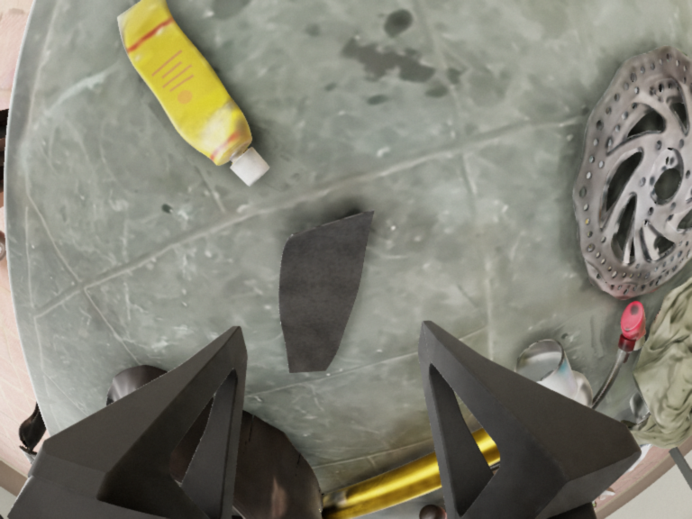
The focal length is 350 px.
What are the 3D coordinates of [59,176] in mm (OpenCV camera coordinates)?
(-151, -44, 136)

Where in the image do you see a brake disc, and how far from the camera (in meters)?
(685, 260), 0.174 meters

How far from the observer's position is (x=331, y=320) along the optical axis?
0.608 ft

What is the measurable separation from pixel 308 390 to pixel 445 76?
0.646 ft

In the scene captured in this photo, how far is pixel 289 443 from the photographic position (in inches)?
9.45

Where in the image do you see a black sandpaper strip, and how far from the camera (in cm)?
(307, 259), 16.7 cm

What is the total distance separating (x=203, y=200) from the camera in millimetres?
151

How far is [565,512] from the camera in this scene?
0.046m

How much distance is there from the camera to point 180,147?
13.8cm

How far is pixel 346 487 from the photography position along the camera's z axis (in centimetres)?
28.3

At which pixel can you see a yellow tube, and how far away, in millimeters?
(160,58), 111 millimeters

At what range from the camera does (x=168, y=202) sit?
15.0 centimetres

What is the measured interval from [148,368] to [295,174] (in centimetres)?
16.3

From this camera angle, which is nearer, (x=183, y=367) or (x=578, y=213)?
(x=183, y=367)

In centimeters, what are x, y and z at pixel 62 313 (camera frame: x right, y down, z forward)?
(-19.0, 3.6, 17.7)

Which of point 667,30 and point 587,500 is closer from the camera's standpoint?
point 587,500

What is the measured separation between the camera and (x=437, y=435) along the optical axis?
0.094 m

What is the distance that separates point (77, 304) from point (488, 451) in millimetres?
308

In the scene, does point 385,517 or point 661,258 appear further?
point 385,517

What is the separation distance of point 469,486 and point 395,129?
0.442 feet
